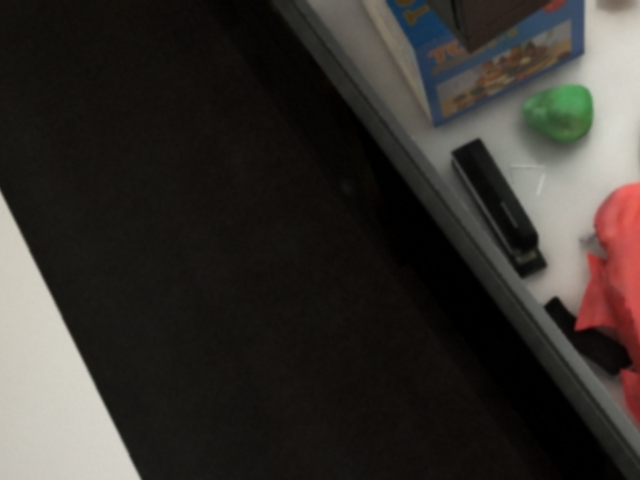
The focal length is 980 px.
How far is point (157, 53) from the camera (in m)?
2.424
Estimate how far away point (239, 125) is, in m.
2.289
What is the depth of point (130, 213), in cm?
226.3
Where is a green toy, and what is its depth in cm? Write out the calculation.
Location: (562, 117)
Edges: (522, 113), (593, 113)
Span in the image = 593 − 522 = 71 px
Physical span ≈ 7.9 cm
Depth = focal length × physical span ÷ span in the image = 980 × 7.9 ÷ 71 = 109.0 cm
